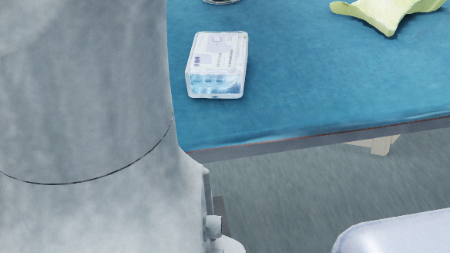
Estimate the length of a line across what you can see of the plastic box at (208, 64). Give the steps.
Physical size ≈ 6.0 cm
Endpoints: (187, 64), (246, 65)
Size in the image = √((246 − 187)² + (65 − 64)²) = 59 px
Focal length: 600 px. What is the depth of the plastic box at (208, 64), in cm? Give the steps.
Depth = focal length × physical size / size in the image = 600 × 6.0 / 59 = 61.0 cm
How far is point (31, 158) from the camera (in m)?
0.30
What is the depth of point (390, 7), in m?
0.70
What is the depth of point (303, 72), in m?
0.64
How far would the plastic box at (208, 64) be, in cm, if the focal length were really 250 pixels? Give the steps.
Depth = focal length × physical size / size in the image = 250 × 6.0 / 59 = 25.4 cm
